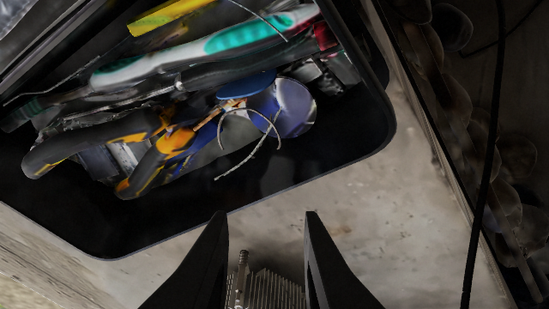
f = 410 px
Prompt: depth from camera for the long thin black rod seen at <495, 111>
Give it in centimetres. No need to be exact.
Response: Looks like 30 cm.

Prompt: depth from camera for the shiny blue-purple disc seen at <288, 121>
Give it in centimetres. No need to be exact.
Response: Looks like 20 cm.

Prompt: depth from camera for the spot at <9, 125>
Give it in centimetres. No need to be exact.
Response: Looks like 22 cm.

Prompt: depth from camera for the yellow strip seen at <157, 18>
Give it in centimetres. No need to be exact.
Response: Looks like 18 cm.

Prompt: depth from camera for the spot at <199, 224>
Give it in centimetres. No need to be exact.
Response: Looks like 22 cm.

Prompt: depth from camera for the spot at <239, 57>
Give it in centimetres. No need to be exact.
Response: Looks like 18 cm.

